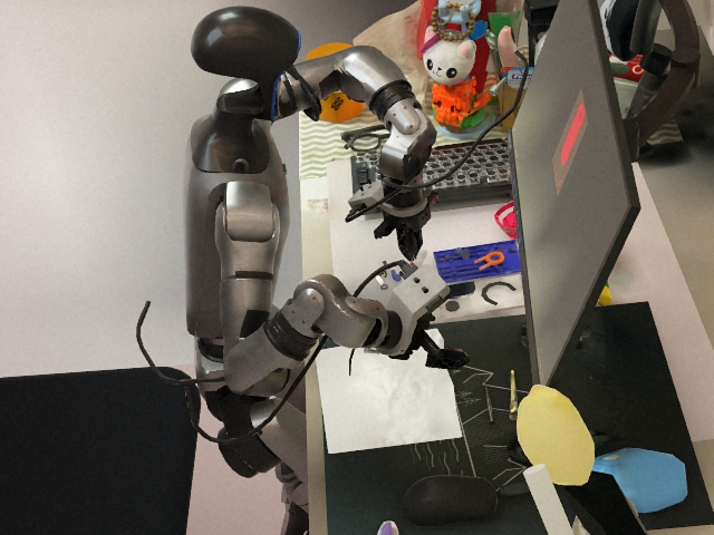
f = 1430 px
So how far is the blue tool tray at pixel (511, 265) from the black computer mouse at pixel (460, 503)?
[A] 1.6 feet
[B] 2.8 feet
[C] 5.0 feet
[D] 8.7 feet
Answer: [A]
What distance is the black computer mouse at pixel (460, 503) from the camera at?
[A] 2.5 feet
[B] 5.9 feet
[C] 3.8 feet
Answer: [B]
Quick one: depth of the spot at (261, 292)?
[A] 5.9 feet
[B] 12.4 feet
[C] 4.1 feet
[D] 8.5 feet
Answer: [A]
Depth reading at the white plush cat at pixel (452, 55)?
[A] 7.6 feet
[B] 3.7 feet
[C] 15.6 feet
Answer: [A]
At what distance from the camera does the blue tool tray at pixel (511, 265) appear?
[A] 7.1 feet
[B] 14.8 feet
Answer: [A]
